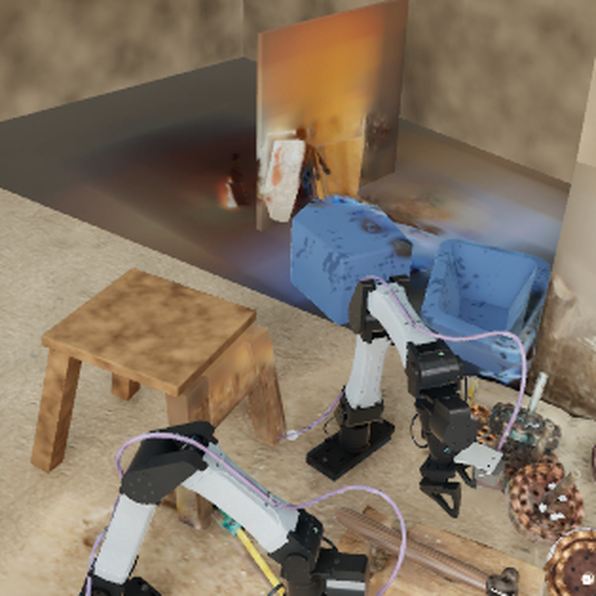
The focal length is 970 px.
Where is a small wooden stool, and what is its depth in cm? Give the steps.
Position in the image: (190, 365)
Endpoints: (45, 376), (273, 349)
Apparent span = sqrt((273 - 45)^2 + (376 - 349)^2) = 230 px
Real span: about 43.3 cm
Distance = focal length * real span / apparent span = 970 * 43.3 / 230 = 182.6 cm
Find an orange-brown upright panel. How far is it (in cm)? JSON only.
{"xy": [302, 145], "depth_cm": 255.7}
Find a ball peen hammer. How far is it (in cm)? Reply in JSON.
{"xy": [441, 562], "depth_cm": 164.3}
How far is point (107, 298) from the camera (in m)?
1.893
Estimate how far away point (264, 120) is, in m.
2.705
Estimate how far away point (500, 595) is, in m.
1.593
